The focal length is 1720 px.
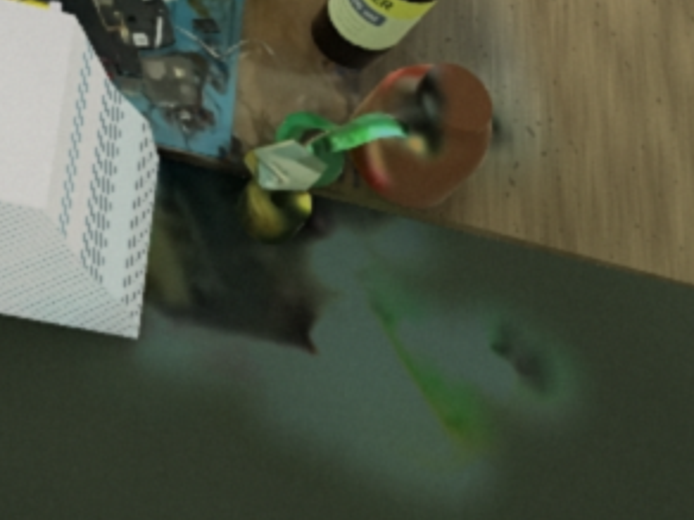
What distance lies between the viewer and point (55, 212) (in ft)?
2.969

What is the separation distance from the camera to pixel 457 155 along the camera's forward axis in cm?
106.6

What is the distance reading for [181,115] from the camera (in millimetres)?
1082

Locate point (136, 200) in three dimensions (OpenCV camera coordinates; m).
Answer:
(-0.122, -0.035, 1.006)

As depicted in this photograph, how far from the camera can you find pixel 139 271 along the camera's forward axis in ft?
3.310

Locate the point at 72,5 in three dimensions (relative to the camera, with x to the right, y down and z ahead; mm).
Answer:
(-172, -159, 1079)

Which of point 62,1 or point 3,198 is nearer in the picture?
point 3,198

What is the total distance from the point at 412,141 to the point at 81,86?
8.54 inches

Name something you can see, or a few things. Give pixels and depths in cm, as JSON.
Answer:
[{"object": "white box", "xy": [29, 193], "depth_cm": 89.2}, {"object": "black phone component", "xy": [134, 20], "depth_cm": 109.4}, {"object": "rounded reddish-brown container", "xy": [459, 131], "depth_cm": 105.5}]

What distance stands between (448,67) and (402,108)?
0.039 meters

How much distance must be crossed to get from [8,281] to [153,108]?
177 mm

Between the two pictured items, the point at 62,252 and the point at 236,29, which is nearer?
the point at 62,252

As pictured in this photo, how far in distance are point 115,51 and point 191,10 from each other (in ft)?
0.228

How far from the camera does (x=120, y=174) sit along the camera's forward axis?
99.4 centimetres

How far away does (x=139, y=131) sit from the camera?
102.3 cm

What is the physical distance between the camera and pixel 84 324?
99.1 cm

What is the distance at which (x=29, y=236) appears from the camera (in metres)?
0.912
